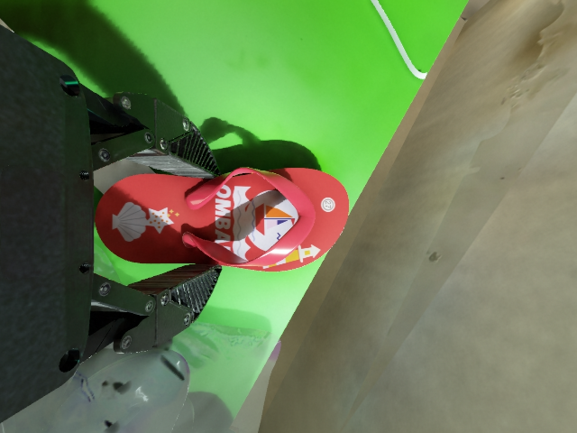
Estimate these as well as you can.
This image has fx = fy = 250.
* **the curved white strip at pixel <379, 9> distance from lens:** 24.0 cm
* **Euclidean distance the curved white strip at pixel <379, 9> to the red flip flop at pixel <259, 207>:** 22.9 cm
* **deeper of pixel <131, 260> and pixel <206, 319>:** Pixel <206, 319>
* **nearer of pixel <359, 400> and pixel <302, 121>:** Pixel <302, 121>
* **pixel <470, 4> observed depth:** 121.8 cm
